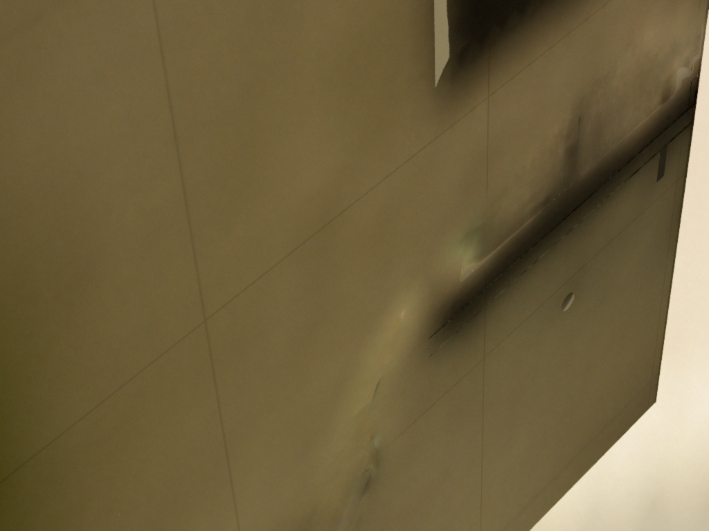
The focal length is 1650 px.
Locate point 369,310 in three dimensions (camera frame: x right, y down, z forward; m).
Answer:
(0.023, 0.068, 2.524)

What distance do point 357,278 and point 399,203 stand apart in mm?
127

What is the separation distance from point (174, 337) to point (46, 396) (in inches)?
8.43

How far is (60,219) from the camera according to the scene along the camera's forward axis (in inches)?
73.88

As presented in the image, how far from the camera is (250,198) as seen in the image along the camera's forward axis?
2.143m

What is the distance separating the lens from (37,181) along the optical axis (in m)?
1.817

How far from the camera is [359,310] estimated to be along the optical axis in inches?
98.46

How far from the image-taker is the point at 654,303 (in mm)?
3445

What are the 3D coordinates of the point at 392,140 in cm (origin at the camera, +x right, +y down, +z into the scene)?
(5.4, -17.8, 234.5)

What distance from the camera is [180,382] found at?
2.220m

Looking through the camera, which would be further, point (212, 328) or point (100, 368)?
point (212, 328)

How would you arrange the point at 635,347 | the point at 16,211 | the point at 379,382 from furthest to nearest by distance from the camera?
the point at 635,347 > the point at 379,382 > the point at 16,211

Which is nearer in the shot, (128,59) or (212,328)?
(128,59)

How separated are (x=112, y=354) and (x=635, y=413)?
1.865m

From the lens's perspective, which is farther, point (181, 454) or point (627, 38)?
point (627, 38)

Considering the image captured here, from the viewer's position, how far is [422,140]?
2408 mm

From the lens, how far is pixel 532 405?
3199 mm

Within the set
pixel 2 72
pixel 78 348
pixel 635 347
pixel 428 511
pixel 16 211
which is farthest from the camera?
pixel 635 347

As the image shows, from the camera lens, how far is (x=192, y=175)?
2027 mm

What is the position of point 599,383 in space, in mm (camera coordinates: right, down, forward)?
(508, 245, 3416)

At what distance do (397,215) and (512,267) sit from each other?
1.463 ft

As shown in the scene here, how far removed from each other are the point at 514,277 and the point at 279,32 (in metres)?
0.966

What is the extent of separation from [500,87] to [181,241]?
26.28 inches
